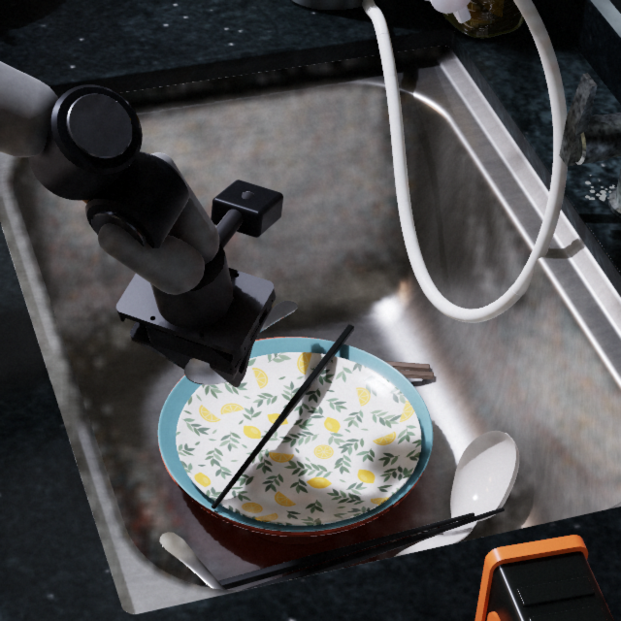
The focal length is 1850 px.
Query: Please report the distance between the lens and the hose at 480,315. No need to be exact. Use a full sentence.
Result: The camera is separated from the hose at 480,315 by 5 feet.
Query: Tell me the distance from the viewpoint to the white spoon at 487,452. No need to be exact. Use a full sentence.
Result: The camera is separated from the white spoon at 487,452 by 5 feet.
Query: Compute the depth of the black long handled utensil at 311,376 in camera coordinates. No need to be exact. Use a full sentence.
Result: The black long handled utensil at 311,376 has a depth from the camera of 5 feet.
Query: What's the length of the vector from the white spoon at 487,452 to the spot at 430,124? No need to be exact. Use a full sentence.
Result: The vector from the white spoon at 487,452 to the spot at 430,124 has a length of 1 foot.
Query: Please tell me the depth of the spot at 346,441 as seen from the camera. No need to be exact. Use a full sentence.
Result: From the viewpoint of this photo, the spot at 346,441 is 5 feet away.
